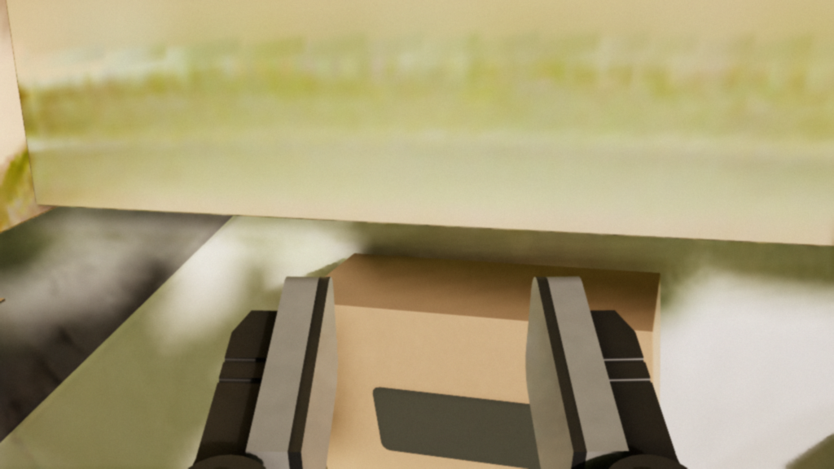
Query: Relative to the hand, does the spot at 691,418 fall on the left or right? Tell me briefly.
Result: Going by the photo, right.
Query: How much farther forward along the tool axis is the spot at 682,451 than the fingertips? Tell me briefly.
Result: About 7.1in, forward only.
Query: How far are the fingers' ends from the spot at 394,244? Tell me briefly.
Result: I estimate 10.6in.
Query: Determine if the end effector, advanced 4in along its pointing direction, would still be short of the spot at 691,418. Write 1 for yes and 0 for no.
Result: 1
Query: The spot at 682,451, relative to the gripper: left side or right side? Tell me briefly.
Result: For the spot at 682,451, it's right.
